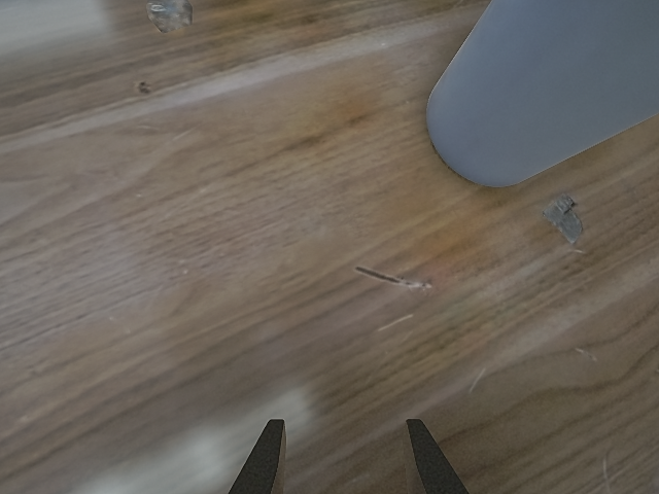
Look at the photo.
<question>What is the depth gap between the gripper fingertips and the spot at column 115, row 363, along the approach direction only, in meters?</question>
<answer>0.045</answer>
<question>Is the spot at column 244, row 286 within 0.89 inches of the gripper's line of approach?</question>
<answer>no</answer>
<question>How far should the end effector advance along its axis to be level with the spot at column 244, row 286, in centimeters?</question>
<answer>7.5</answer>
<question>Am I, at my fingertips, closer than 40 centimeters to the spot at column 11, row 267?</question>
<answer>yes</answer>
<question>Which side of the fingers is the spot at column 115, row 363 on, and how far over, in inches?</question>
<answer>left by 3.5</answer>
